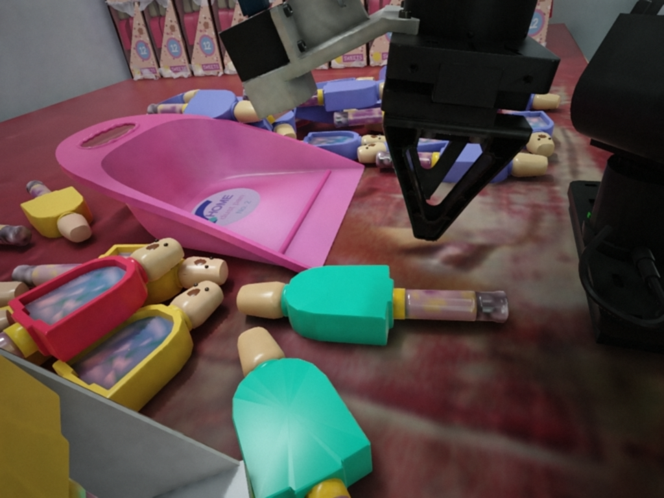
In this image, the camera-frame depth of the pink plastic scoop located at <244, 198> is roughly 487 mm.
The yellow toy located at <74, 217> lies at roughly 435 mm from the camera.
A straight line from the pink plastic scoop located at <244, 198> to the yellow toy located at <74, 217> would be 178 mm long.
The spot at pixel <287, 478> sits 186 mm from the camera.
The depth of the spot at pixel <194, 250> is 404 mm.
